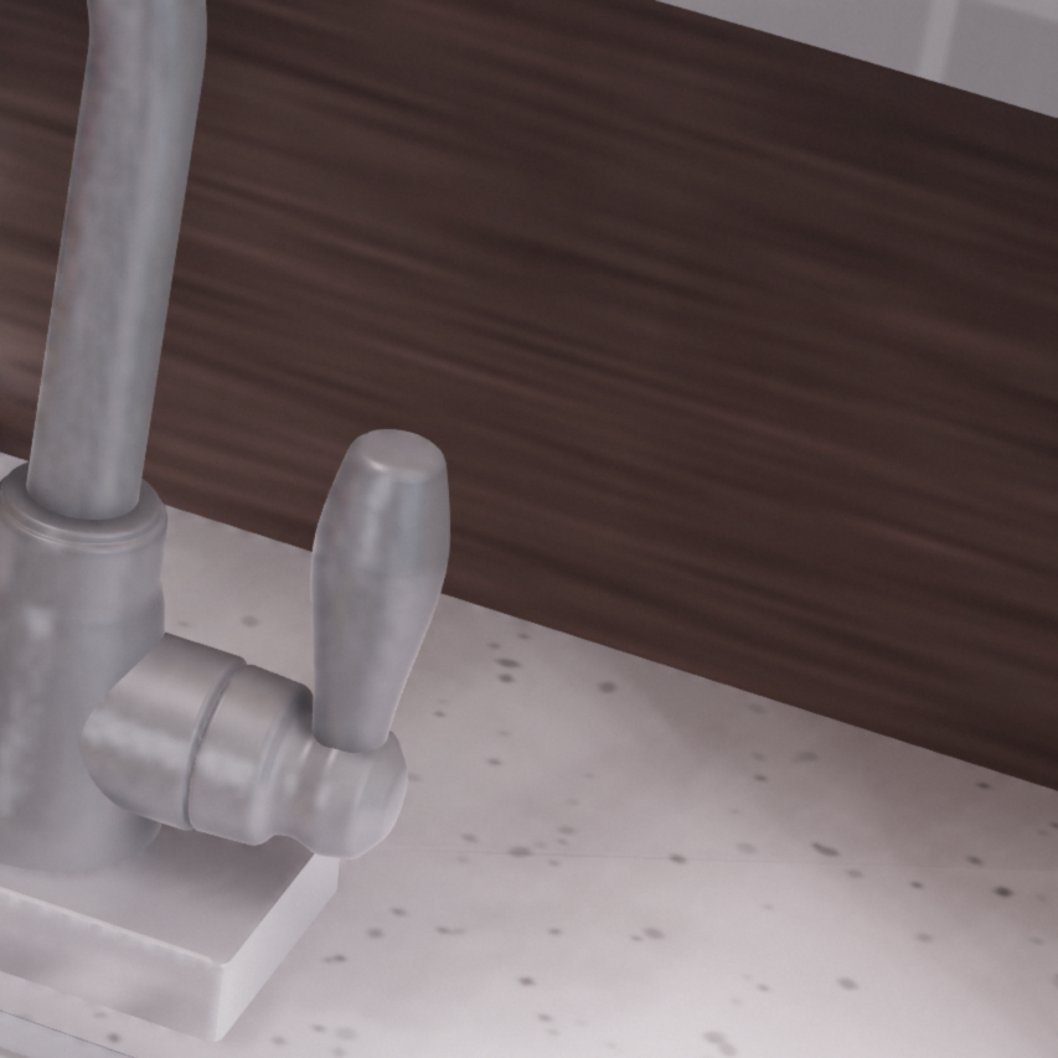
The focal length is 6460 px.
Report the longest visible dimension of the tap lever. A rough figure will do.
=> 6 centimetres
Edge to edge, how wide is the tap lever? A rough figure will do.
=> 2 centimetres
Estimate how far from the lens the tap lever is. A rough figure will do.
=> 103 centimetres
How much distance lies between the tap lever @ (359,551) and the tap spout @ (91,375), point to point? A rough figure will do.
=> 5 centimetres
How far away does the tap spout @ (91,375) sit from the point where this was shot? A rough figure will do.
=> 104 centimetres
